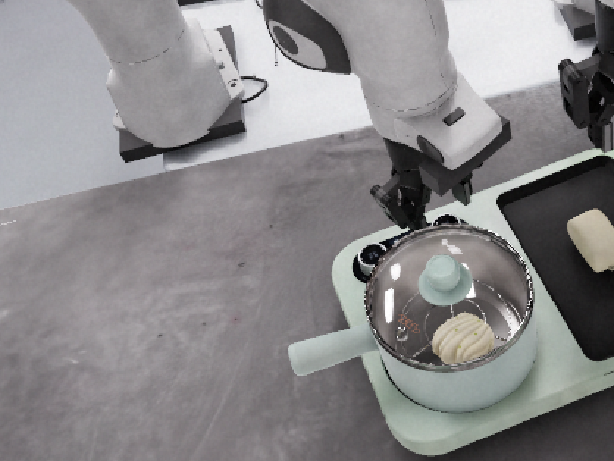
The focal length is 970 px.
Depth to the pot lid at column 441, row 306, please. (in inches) 34.6 inches
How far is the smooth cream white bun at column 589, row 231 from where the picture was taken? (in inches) 38.2 inches
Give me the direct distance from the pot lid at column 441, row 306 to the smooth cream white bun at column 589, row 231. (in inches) 7.8 inches
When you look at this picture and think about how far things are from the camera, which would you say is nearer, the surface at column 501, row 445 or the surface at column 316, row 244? the surface at column 501, row 445
